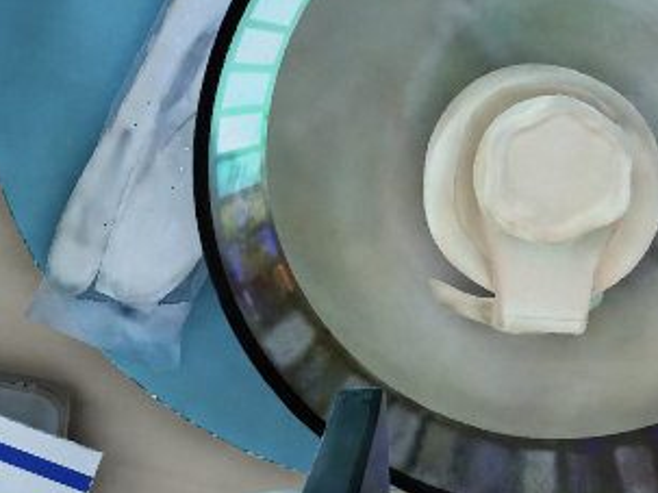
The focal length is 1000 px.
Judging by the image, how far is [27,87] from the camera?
0.317 m

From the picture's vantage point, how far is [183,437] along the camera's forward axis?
36.7 cm

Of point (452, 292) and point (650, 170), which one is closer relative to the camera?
point (650, 170)

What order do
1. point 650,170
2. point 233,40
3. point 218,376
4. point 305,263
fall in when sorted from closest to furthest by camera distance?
1. point 233,40
2. point 650,170
3. point 305,263
4. point 218,376

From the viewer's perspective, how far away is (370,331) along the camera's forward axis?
0.997ft

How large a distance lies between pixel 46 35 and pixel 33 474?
5.85 inches

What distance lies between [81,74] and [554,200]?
0.155 metres

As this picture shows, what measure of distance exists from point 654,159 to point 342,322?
102mm

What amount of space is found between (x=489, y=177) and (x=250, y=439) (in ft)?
0.447

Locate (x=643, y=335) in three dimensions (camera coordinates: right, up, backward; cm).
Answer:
(9.8, -2.8, -30.8)

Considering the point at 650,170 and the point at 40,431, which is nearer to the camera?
the point at 650,170

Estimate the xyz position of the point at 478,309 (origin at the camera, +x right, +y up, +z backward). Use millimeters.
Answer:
(46, -19, -309)

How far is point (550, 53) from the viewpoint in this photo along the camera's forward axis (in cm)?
29.7

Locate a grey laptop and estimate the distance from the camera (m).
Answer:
(5, 394), 0.349 m

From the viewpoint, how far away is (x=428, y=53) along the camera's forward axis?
0.989 feet

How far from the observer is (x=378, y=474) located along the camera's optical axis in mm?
142

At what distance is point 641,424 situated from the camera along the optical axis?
0.966ft

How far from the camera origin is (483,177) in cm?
26.3
